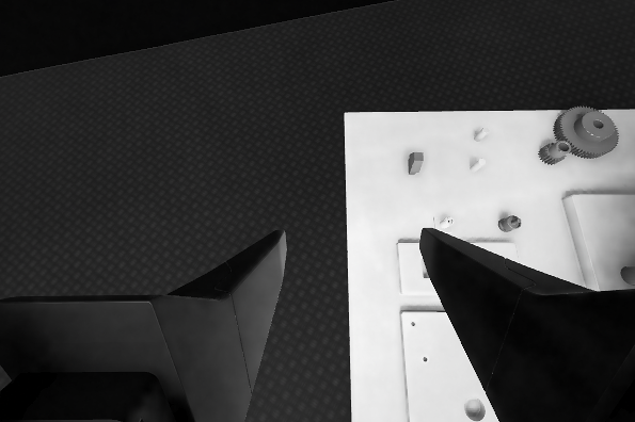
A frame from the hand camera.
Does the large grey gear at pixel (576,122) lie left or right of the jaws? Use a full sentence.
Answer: From the hand's current position, the large grey gear at pixel (576,122) is to the right.
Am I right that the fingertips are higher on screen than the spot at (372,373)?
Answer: Yes.
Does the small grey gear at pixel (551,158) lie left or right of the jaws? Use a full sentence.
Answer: From the hand's current position, the small grey gear at pixel (551,158) is to the right.
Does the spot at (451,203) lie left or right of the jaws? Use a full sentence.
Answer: From the hand's current position, the spot at (451,203) is to the right.
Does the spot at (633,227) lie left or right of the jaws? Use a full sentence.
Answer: From the hand's current position, the spot at (633,227) is to the right.
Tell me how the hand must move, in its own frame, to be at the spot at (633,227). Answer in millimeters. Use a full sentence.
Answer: Using the gripper's own axes, the move from the fingertips to the spot at (633,227) is 291 mm to the right, 60 mm down and 131 mm forward.
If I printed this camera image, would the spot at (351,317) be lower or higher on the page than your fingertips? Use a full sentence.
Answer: In the camera image, the spot at (351,317) appears lower than the fingertips.
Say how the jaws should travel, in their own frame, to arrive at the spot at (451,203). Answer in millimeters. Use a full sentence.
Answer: Measured from the fingertips in the end effector's frame, the spot at (451,203) lies 125 mm to the right, 47 mm down and 163 mm forward.
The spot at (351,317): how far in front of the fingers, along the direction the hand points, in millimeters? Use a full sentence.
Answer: Along the gripper's pointing direction, the spot at (351,317) lies ahead of the fingertips by 90 mm.
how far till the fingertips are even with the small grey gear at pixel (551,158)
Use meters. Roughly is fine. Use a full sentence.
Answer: Measured along the approach axis, the fingertips are short of the small grey gear at pixel (551,158) by 0.19 m.
